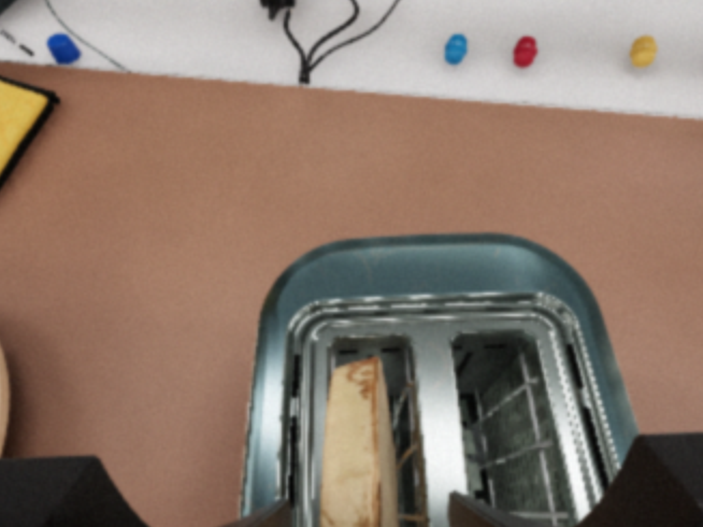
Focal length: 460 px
* **lens-to-bread slice at (357,480) distance:** 5.5 inches
* **less depth (pixel (534,463) vs pixel (246,282)):** pixel (534,463)
* **pixel (194,7) to pixel (177,330) dist:** 18.8 inches
* **real distance pixel (534,463) to the bread slice at (357,480):** 4.7 inches
* **camera depth of pixel (177,330):** 15.5 inches
* **range to pixel (106,347):** 15.3 inches
* **pixel (424,325) distance from viewpoint:** 7.8 inches
